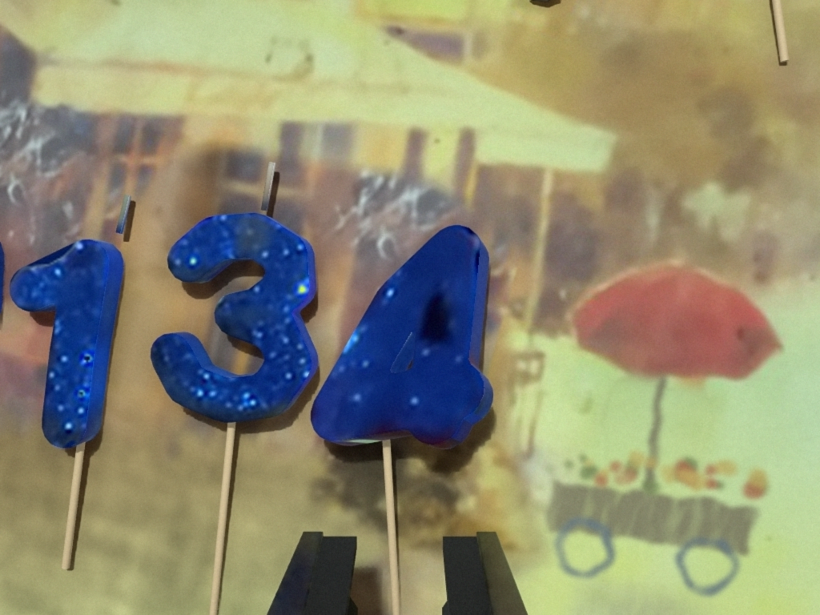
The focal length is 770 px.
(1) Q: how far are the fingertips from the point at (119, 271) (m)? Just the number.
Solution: 0.108
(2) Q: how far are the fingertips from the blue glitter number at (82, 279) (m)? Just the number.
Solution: 0.110
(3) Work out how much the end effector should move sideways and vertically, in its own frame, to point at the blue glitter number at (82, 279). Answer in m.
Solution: left 0.082, then up 0.062
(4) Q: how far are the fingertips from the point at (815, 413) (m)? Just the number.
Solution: 0.111
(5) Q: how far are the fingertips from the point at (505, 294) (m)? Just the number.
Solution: 0.075
